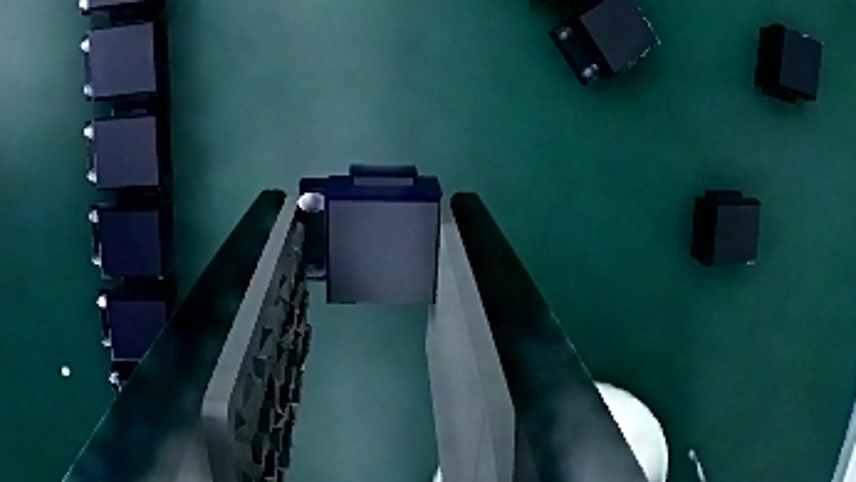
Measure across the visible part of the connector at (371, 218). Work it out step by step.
True size ≈ 1.8 cm
Opposite edges: (371, 166), (371, 304)
Size in pixels = 304 - 166 = 138 px
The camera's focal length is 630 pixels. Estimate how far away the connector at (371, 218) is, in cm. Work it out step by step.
Distance = focal length × true size / size in pixels = 630 × 1.8 / 138 = 8.2 cm
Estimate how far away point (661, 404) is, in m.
0.155
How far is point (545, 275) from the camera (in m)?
0.143
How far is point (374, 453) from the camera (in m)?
0.155
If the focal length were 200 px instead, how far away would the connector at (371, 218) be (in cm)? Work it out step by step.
Distance = focal length × true size / size in pixels = 200 × 1.8 / 138 = 2.6 cm
